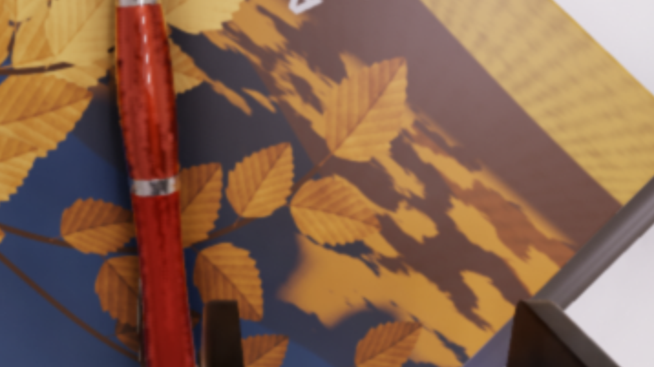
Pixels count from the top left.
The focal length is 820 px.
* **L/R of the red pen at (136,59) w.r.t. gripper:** left
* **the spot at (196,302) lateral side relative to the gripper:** left
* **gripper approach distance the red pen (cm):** 2.7
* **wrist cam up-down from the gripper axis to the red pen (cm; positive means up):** 5.3
